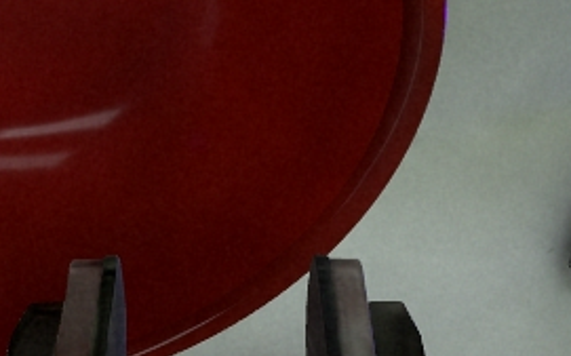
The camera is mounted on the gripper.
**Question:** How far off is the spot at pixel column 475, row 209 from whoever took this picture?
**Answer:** It's 32.6 cm away.

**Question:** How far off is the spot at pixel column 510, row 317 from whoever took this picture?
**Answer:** It's 39.4 cm away.

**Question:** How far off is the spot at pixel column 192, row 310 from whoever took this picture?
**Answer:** It's 20.6 cm away.

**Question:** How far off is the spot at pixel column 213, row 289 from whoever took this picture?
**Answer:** It's 20.6 cm away.

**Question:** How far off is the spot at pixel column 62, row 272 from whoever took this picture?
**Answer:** It's 21.4 cm away.

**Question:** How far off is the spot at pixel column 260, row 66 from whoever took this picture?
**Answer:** It's 20.4 cm away.

